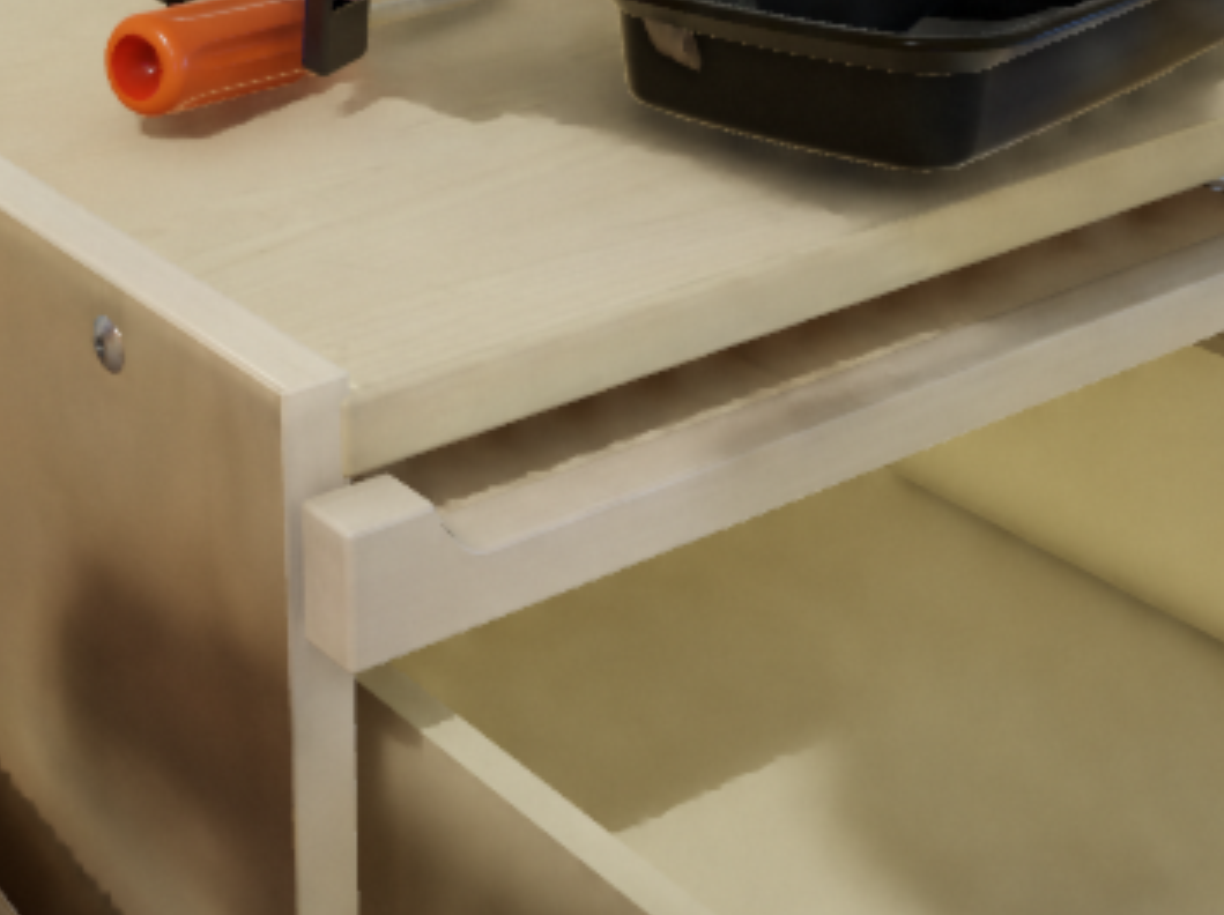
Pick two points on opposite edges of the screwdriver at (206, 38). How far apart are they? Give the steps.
Real span: about 2.9 cm
Endpoints: (199, 0), (219, 99)
Span in the image = sqrt((219 - 199)^2 + (99 - 0)^2) = 101 px
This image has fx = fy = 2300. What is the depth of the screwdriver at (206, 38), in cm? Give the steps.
Distance from the camera = focal length * real span / span in the image = 2300 * 2.9 / 101 = 66.0 cm
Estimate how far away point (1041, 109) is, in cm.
61.9
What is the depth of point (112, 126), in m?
0.666
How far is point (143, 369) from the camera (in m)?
0.546
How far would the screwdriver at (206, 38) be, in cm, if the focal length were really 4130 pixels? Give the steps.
Distance from the camera = focal length * real span / span in the image = 4130 * 2.9 / 101 = 118.6 cm
